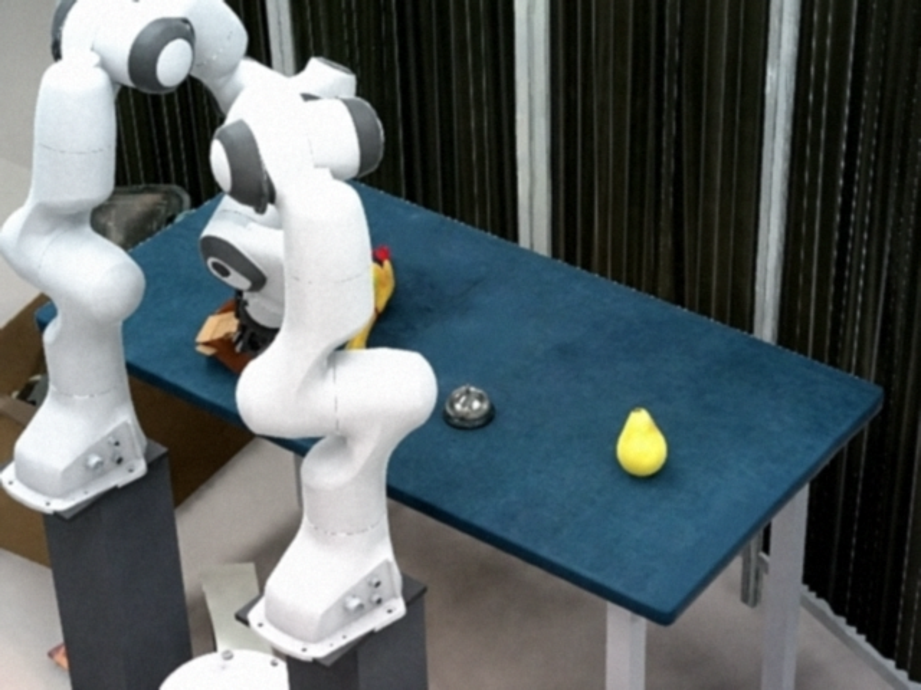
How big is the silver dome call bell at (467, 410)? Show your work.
Physical size ≈ 7.0 cm
Opposite edges: (452, 426), (485, 393)
Size in pixels = √((485 − 452)² + (426 − 393)²) = 47 px
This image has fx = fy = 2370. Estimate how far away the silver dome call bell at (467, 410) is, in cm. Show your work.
Depth = focal length × physical size ÷ size in pixels = 2370 × 7.0 ÷ 47 = 353.0 cm
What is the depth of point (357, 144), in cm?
294.3
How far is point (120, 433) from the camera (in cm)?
344.1
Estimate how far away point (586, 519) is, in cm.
336.7
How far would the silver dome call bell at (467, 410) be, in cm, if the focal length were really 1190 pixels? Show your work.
Depth = focal length × physical size ÷ size in pixels = 1190 × 7.0 ÷ 47 = 177.2 cm
